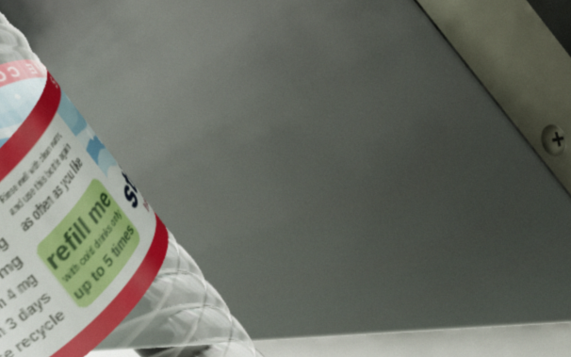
The z-distance from the camera to the point at [354, 256] is 50.4 centimeters.
The nearer to the camera, of the point at [228, 269] and the point at [532, 203], is the point at [532, 203].
Measured point to point, the point at [228, 269] and the point at [263, 171] are 4.4 centimeters apart.
The distance from the camera to the point at [497, 147] is 44.9 centimeters.
In this image, the depth of the point at [263, 171] is roughly 50.1 centimeters.
From the lens, the point at [290, 131] is about 48.5 centimeters away.
The picture puts the point at [333, 234] at a depth of 50.3 centimeters.
